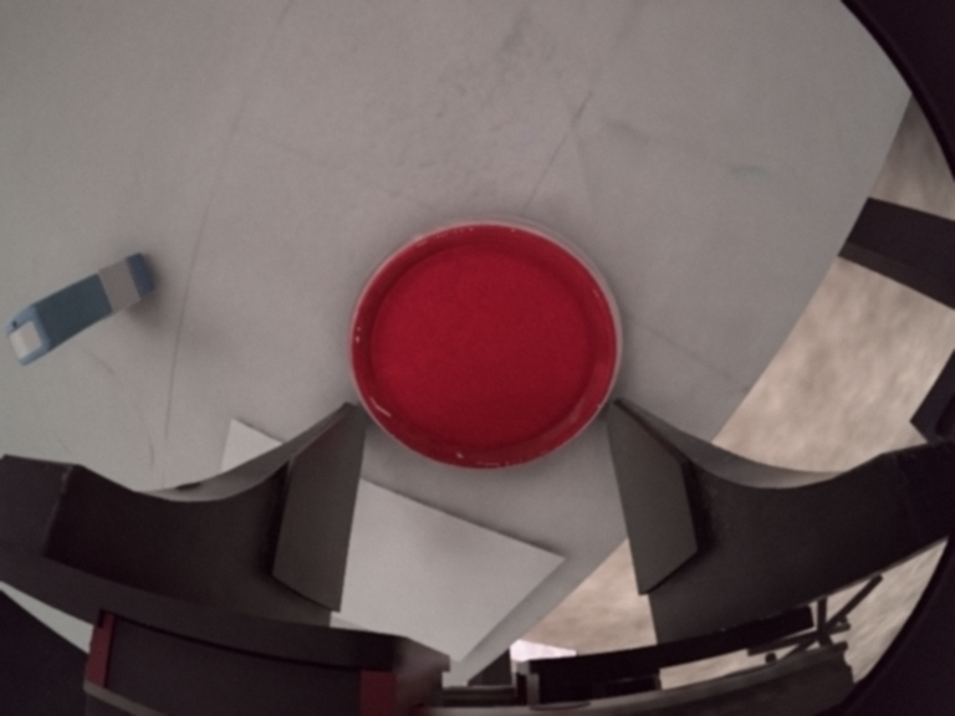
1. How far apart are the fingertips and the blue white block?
Roughly 0.126m.
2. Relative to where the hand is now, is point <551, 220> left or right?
Right.
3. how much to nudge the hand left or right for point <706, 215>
Right: 0.070m.
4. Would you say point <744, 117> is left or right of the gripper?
Right.
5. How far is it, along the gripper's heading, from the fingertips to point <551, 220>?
Roughly 0.029m.
